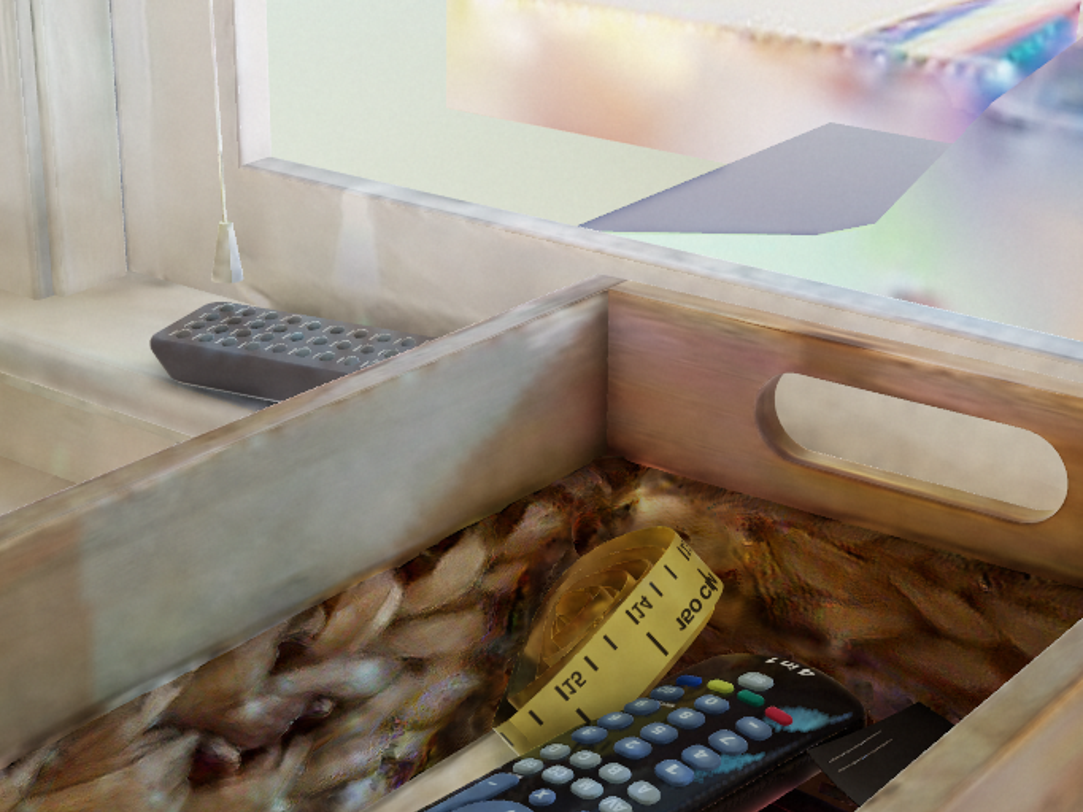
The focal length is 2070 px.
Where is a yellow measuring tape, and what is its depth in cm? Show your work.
Pixel: (596, 663)
Edges: (501, 737), (690, 548)
Apparent span = sqrt((690 - 501)^2 + (737 - 548)^2) = 267 px
Real span ≈ 6.7 cm
Depth = focal length * real span / apparent span = 2070 * 6.7 / 267 = 51.9 cm
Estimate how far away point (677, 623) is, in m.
0.504
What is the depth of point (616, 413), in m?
0.549
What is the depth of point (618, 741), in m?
0.476
